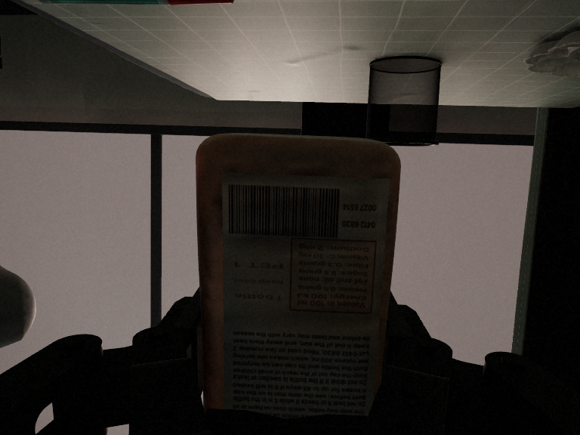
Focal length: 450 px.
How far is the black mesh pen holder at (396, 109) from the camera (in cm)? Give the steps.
Real span ≈ 8.1 cm
Edge pixels: (367, 99), (438, 102)
Span in pixels = sqrt((438 - 367)^2 + (102 - 99)^2) = 71 px
Depth = focal length * real span / span in pixels = 450 * 8.1 / 71 = 51.3 cm
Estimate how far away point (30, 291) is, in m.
0.629
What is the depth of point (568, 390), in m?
0.094
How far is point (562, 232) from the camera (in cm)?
92.8
